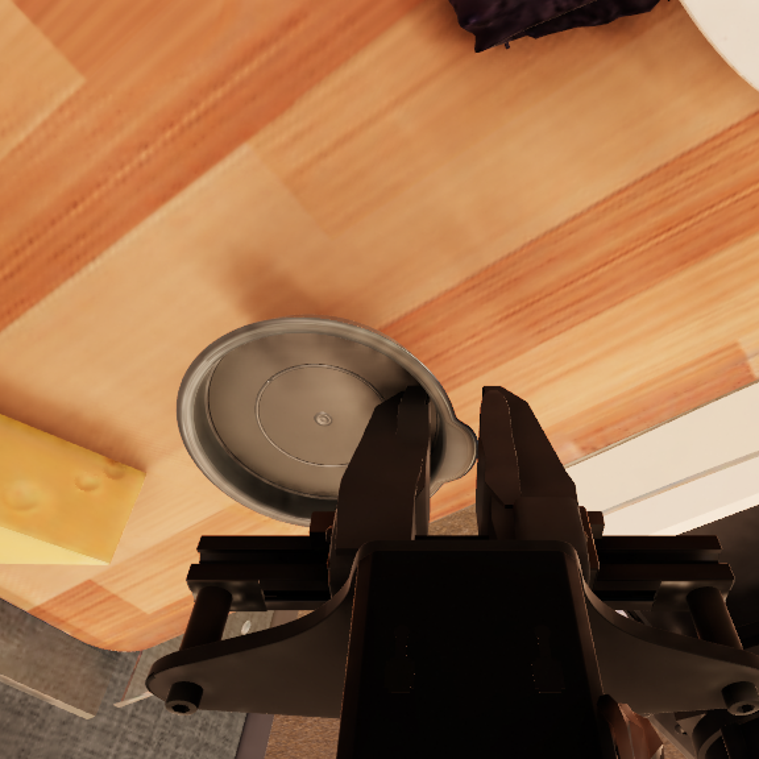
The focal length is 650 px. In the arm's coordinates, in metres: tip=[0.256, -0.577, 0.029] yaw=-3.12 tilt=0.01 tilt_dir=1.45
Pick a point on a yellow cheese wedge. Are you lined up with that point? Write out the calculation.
Yellow cheese wedge: pixel (59, 482)
Spot straight below the gripper: (450, 337)
Offset right in the picture ≈ -0.119 m
Offset up in the picture ≈ -0.043 m
Picture right, in the arm's axes = (cos(yaw), sin(yaw)) = (cos(-3.12), sin(-3.12)) = (-1.000, -0.022)
Picture up, in the arm's axes = (-sin(yaw), cos(yaw)) = (0.022, -1.000)
Move = offset right * picture right + offset up * picture up = -0.119 * (-1.000, -0.022) + (-0.043) * (0.022, -1.000) = (0.118, 0.046) m
Target = tip + move = (0.256, -0.577) + (0.118, 0.046) = (0.374, -0.531) m
Distance to move = sqrt(0.118^2 + 0.046^2) = 0.127 m
Lined up (within 0.02 m)? 0.127 >= 0.02, so no
